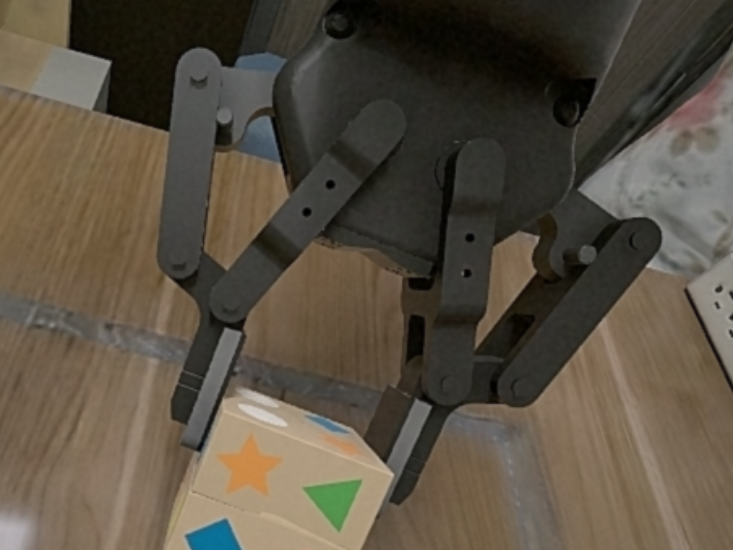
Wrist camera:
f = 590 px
Judging by eye, pixel (214, 8) is 63.2 inches from the camera.
Looking at pixel (568, 446) and the wooden puzzle cube at (295, 490), what sits nearer the lens is the wooden puzzle cube at (295, 490).
Comparing pixel (273, 502) and pixel (109, 529), the smaller distance from the camera belongs to pixel (273, 502).
The segment joining pixel (109, 529) and the wooden puzzle cube at (295, 490) has a length of 6.4 inches.
The distance from pixel (214, 8) to pixel (568, 446) is 59.8 inches.
The estimated depth of pixel (602, 30) from the camera is 6.4 inches.
The camera sees pixel (111, 344) at a depth of 12.8 inches.
Judging by eye, pixel (453, 360) is 6.8 inches from the camera.
